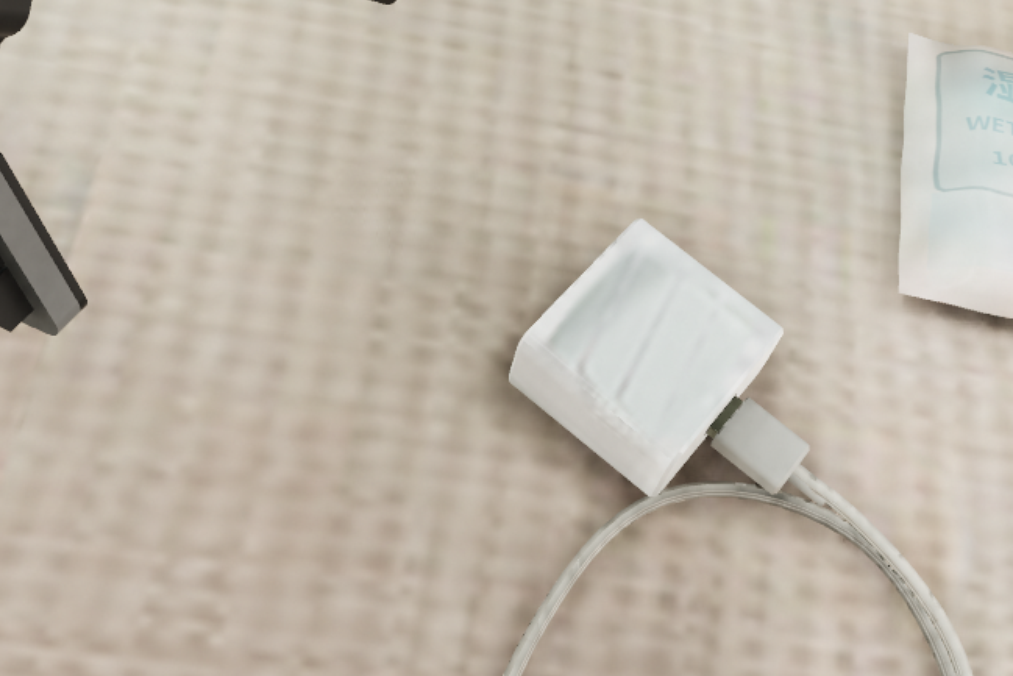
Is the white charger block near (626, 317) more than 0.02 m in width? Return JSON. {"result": true}
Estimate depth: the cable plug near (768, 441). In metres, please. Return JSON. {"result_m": 0.393}
